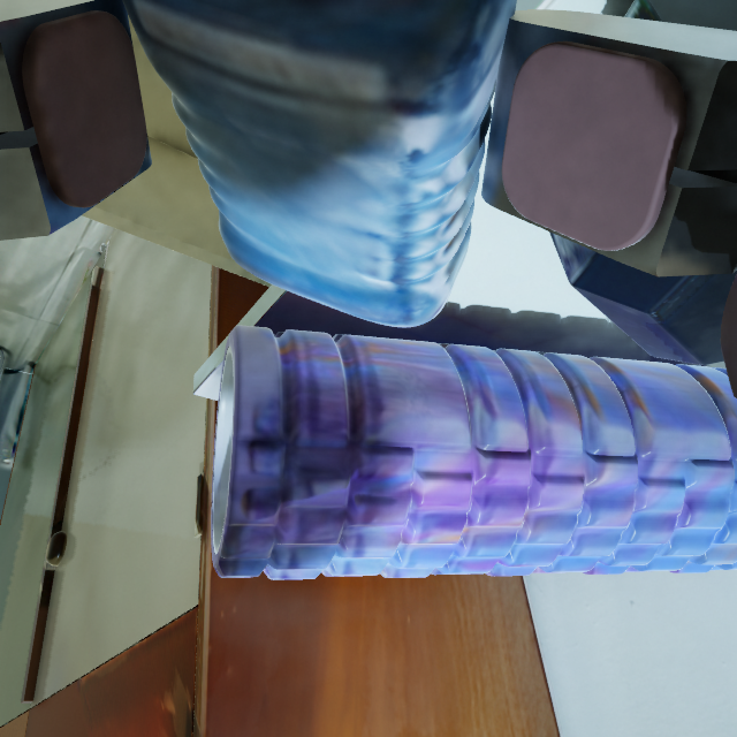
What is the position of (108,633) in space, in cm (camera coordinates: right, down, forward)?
(-28.0, 28.6, 70.9)

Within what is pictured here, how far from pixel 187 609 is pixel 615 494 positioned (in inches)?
15.45

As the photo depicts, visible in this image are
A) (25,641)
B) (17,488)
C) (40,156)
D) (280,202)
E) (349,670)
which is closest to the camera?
(40,156)

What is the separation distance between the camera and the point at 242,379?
303 mm

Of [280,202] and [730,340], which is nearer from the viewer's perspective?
[730,340]

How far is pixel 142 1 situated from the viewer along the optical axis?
115 millimetres

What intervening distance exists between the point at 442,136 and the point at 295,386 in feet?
0.670

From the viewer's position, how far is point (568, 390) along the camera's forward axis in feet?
1.169

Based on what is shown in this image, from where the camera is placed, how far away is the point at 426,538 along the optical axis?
0.326 metres

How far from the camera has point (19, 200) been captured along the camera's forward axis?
109 millimetres

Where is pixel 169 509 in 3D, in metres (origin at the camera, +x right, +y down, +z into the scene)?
(-0.203, 0.144, 0.670)

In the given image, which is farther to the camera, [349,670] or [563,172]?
[349,670]

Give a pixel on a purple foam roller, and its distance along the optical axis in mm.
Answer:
[440,476], 320 mm

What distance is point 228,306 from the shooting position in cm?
74.4

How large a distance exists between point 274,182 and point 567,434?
242mm

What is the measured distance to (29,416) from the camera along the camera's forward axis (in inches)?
59.30

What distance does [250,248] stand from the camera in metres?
0.185

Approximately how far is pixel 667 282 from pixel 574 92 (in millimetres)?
131
